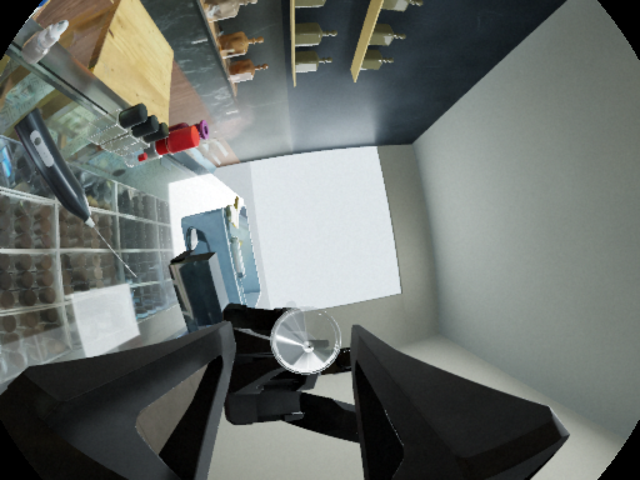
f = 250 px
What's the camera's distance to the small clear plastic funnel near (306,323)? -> 11.2 centimeters
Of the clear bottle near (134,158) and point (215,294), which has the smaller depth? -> the clear bottle near (134,158)
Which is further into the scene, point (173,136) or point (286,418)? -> point (173,136)
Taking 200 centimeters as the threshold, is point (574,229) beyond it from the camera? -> no
